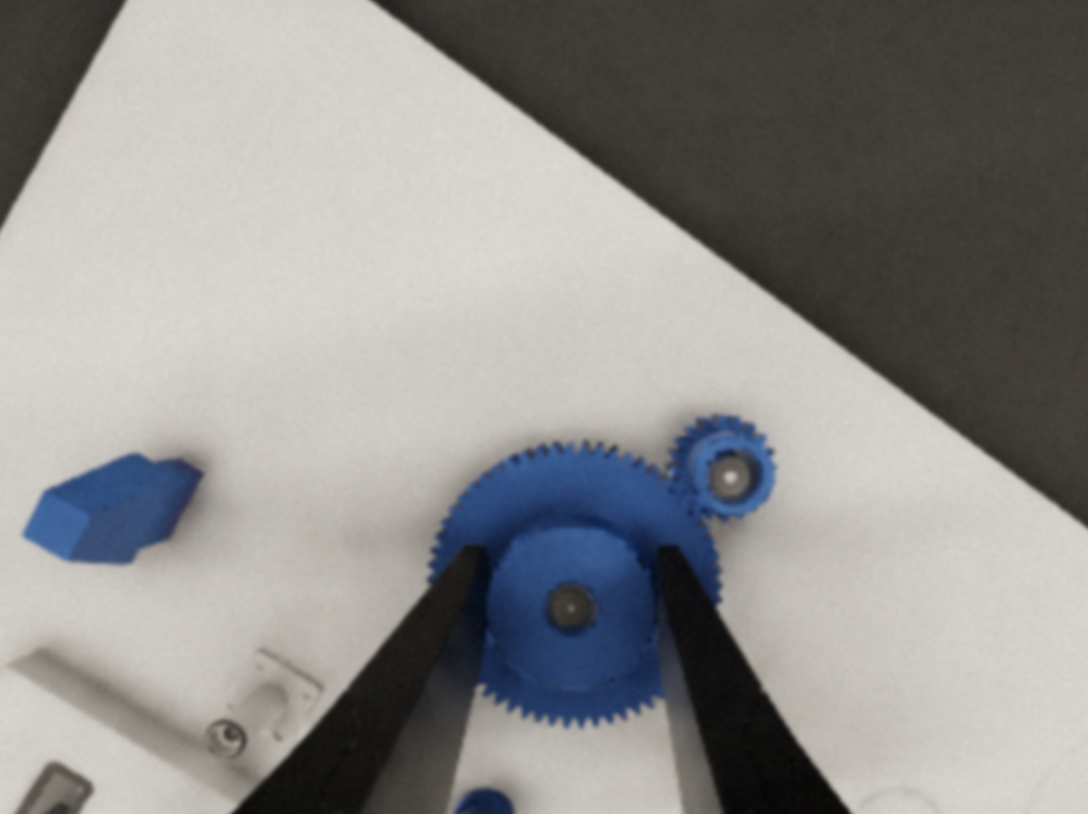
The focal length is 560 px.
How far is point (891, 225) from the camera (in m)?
0.125
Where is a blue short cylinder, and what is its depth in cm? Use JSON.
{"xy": [487, 806], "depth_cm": 12.9}
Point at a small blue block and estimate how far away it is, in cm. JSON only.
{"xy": [128, 488], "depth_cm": 10.6}
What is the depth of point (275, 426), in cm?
12.3
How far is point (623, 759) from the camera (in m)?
0.133
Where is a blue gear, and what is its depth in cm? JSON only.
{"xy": [747, 502], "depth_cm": 10.5}
